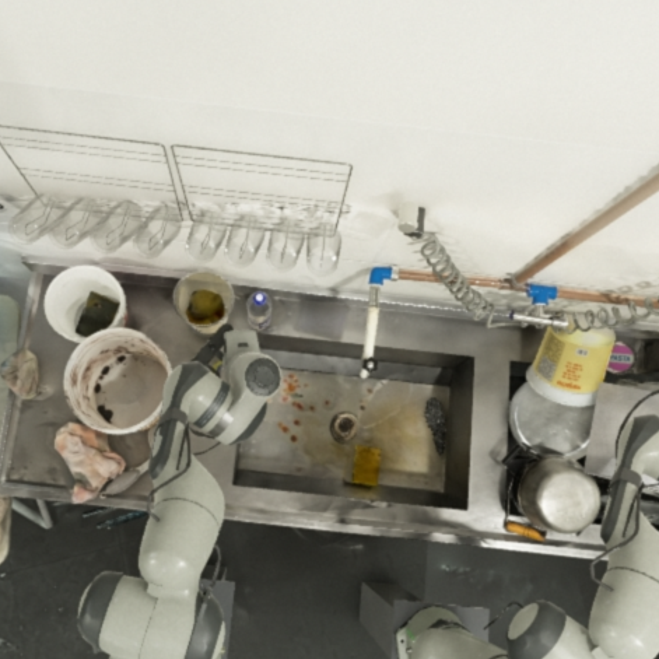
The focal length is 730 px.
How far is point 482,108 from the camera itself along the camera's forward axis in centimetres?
95.7

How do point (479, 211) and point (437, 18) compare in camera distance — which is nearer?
point (437, 18)

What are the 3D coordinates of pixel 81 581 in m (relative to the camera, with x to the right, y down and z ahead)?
(-0.869, 0.883, 2.505)

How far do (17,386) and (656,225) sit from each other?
143.4 cm

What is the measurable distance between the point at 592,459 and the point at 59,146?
131.1 cm

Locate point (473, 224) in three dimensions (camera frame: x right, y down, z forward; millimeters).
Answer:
(261, -191, 1343)

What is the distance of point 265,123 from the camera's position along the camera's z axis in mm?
1037

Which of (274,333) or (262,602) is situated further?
(262,602)

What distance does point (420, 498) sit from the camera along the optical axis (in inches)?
80.59

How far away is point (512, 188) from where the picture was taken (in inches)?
46.53

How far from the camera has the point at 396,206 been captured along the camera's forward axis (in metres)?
1.29

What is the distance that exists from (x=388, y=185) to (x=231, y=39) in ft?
1.41

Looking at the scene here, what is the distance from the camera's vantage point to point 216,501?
113.2 centimetres

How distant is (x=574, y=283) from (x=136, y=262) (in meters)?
1.01

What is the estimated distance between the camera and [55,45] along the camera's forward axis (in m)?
0.88

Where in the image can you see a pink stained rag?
[90, 456]

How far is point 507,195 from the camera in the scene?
1209mm

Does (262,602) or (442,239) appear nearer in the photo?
(442,239)

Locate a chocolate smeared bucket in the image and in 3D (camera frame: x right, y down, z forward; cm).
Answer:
(125, 384), at (-51.6, 13.8, 181.0)
